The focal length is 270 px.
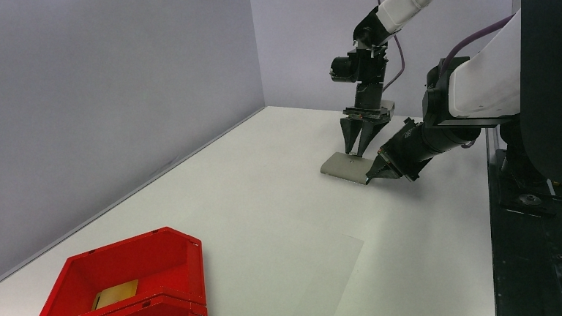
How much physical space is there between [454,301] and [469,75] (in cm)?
27.3

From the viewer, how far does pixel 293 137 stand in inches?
31.41

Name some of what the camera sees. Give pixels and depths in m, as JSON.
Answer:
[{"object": "card holder", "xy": [349, 164], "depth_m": 0.594}, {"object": "red bin", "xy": [170, 254], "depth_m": 0.427}]

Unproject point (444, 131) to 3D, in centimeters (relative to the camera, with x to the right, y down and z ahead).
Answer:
(22.6, -3.7, 37.1)

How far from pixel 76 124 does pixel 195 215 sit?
0.320 m

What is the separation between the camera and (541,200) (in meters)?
0.446

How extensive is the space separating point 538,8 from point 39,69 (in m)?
0.691

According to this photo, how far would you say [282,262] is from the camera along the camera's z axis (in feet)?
1.385

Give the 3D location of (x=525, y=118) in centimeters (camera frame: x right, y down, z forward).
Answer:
(11.7, -1.9, 12.9)

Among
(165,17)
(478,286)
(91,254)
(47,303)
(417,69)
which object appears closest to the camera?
(47,303)

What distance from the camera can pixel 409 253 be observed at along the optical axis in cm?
40.5

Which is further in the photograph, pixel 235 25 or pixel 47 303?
pixel 235 25

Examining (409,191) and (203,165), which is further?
(203,165)

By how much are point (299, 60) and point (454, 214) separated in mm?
699

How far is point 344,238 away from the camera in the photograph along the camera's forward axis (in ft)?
1.467

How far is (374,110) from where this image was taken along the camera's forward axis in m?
0.568

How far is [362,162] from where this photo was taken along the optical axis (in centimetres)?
59.2

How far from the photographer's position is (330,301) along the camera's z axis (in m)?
0.359
